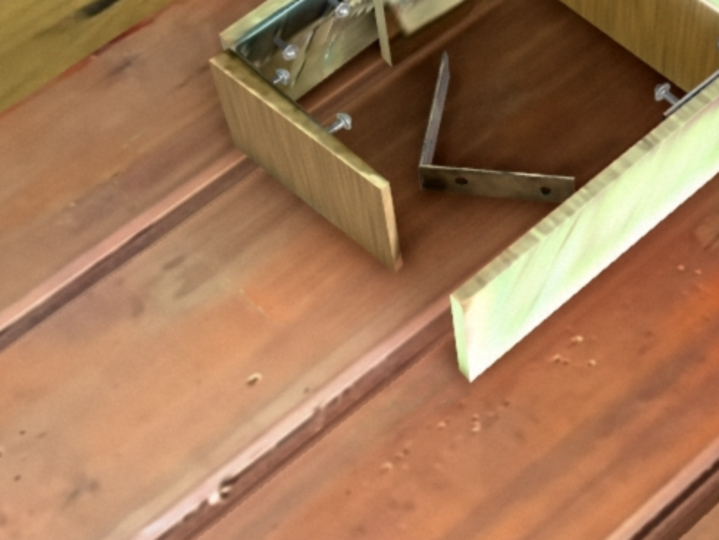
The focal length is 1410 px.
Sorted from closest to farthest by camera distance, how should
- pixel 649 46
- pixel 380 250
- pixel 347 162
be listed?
pixel 347 162 → pixel 380 250 → pixel 649 46

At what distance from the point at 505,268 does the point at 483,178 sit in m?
0.09

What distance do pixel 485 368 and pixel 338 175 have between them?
0.10m

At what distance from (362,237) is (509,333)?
7.9 cm

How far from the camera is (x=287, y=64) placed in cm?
62.6

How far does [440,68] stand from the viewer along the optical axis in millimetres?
625

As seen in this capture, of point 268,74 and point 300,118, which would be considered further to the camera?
point 268,74

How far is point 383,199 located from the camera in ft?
1.79

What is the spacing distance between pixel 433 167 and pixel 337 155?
0.06 metres

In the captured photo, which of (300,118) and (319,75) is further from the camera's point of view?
(319,75)

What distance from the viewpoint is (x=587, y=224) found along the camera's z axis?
0.54m

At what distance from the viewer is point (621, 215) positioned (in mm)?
555

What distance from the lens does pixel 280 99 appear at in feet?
1.87

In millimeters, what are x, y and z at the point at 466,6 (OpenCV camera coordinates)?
(50, -124, 657)

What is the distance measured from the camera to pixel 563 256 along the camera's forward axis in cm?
54.1

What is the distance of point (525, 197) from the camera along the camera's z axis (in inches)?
23.57

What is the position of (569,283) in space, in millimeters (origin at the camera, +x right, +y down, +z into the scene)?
(84, 5, 561)

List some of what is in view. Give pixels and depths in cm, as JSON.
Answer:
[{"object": "metal angle bracket", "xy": [505, 180], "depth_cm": 59.1}]
